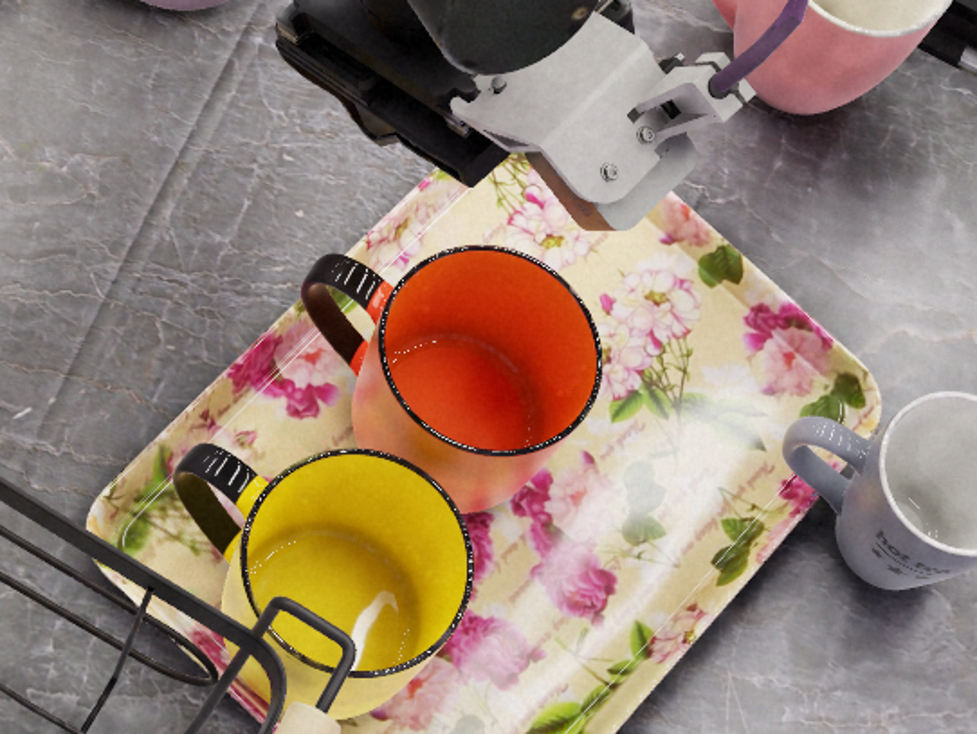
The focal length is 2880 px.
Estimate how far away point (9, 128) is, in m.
1.213
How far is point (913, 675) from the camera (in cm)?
120.6
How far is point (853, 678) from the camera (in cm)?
119.9
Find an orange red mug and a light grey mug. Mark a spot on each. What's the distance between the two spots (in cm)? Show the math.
Orange red mug: at (520, 370), depth ≈ 120.6 cm
Light grey mug: at (941, 449), depth ≈ 120.3 cm
Gap across the image ≈ 17.9 cm
Depth gap = 120.6 − 120.3 = 0.3 cm
Distance = √(gap across the image² + depth gap²) = √(17.9² + 0.3²) = 17.9 cm
